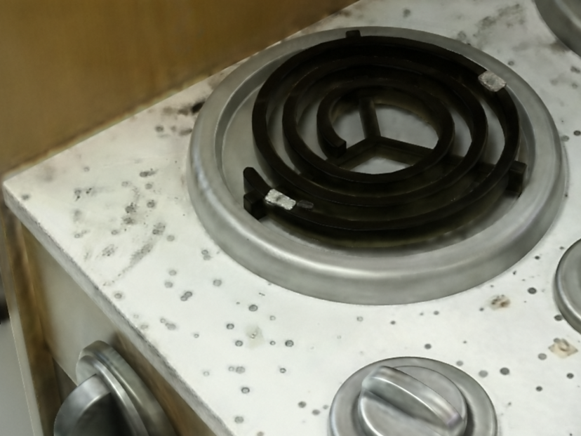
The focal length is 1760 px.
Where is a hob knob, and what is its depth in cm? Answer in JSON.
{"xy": [425, 408], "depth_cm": 54.1}
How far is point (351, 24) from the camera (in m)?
0.69
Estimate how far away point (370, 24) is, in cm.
68.8
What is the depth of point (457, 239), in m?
0.60
